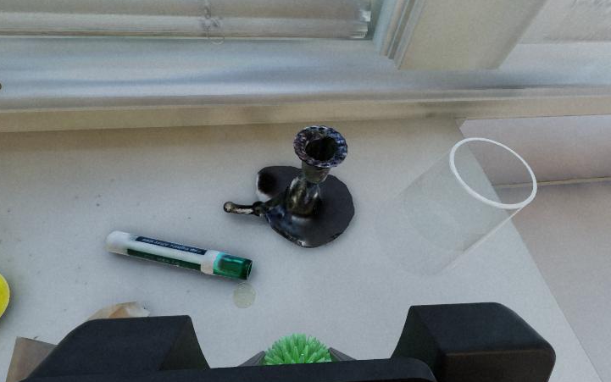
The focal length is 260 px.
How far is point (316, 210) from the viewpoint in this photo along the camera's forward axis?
0.829 feet

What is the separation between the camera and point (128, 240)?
0.217 meters

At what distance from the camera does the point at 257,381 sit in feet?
0.116

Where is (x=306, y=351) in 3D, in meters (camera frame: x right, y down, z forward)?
(0.000, 0.075, 0.124)

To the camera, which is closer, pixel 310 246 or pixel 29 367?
pixel 29 367

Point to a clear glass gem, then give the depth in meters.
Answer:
[247,295], 0.212 meters

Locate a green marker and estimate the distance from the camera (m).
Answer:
(199, 263), 0.213 m

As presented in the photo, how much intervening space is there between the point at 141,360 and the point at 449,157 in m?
0.184

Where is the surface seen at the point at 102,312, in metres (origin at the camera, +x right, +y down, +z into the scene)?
(-0.126, 0.076, 0.164)

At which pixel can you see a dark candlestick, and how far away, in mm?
(322,197), 258 mm

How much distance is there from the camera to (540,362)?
43mm

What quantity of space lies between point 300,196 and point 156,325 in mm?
191

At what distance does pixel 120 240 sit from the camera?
0.709 feet

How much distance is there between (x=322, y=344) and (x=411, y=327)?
0.099m

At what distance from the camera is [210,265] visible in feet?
0.694

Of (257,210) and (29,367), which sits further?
(257,210)

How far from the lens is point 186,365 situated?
4.7cm

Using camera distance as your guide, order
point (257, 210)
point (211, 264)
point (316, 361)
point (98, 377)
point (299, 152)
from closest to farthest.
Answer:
point (98, 377) → point (316, 361) → point (299, 152) → point (211, 264) → point (257, 210)

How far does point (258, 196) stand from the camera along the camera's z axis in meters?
0.263

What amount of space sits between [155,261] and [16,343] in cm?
8.7

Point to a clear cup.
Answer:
(466, 218)
